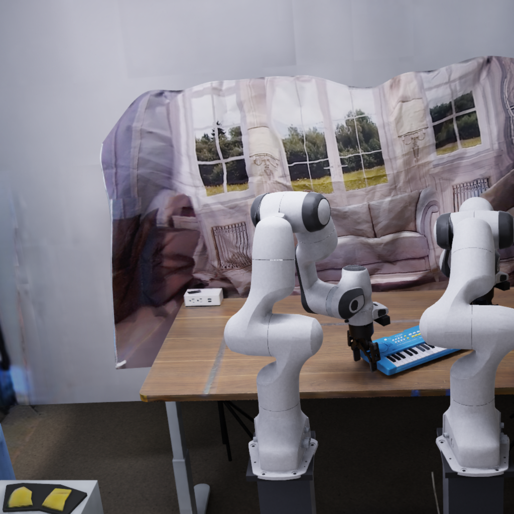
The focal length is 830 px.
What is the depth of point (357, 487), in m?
3.469
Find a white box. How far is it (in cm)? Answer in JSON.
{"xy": [213, 295], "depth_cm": 317.6}
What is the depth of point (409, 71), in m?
3.651
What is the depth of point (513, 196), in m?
3.009
